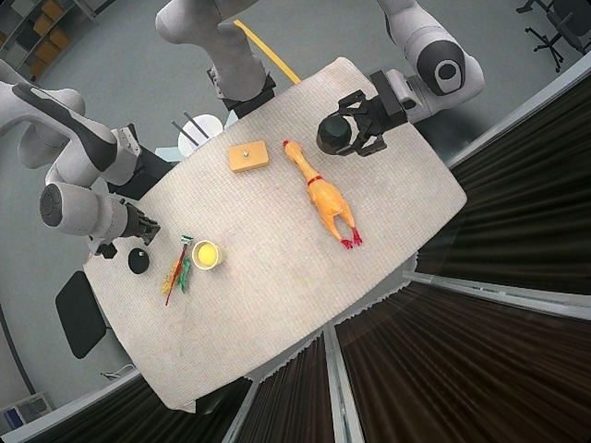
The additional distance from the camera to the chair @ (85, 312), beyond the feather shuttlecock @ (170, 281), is 28.0 centimetres.
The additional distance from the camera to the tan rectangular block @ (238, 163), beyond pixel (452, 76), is 36.7 centimetres.
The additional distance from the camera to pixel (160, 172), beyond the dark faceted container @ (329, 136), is 38.1 centimetres.
